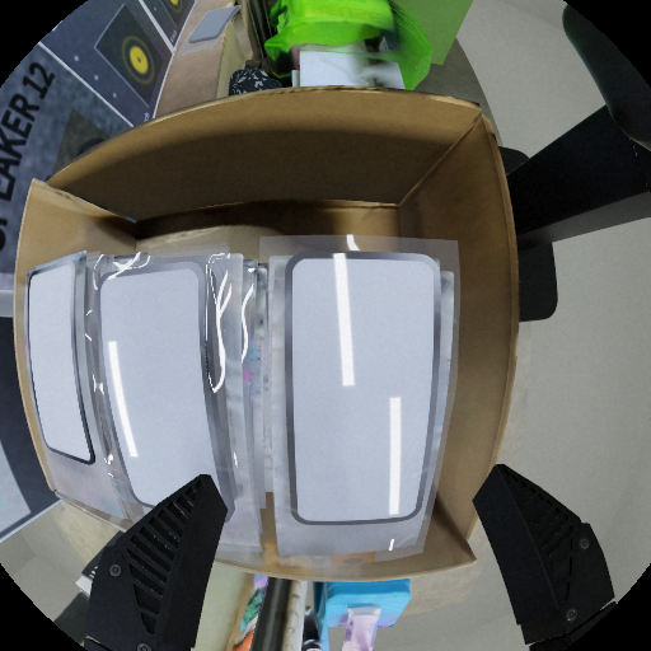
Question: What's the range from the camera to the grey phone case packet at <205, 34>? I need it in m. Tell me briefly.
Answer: Somewhere near 0.345 m.

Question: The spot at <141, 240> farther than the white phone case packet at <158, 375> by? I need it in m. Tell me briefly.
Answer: That's about 0.189 m.

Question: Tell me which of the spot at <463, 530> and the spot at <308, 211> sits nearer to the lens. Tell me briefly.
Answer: The closer one is the spot at <463, 530>.

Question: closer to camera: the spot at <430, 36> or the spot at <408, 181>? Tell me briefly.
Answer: The spot at <408, 181> is closer.

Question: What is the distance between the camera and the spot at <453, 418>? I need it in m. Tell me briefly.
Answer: I'd say 0.201 m.

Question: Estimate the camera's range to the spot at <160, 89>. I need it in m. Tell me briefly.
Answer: 0.360 m or so.

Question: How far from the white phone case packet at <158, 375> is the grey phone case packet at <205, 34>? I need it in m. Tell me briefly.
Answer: Around 0.763 m.

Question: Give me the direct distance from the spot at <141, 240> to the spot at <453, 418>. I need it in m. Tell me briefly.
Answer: About 0.429 m apart.

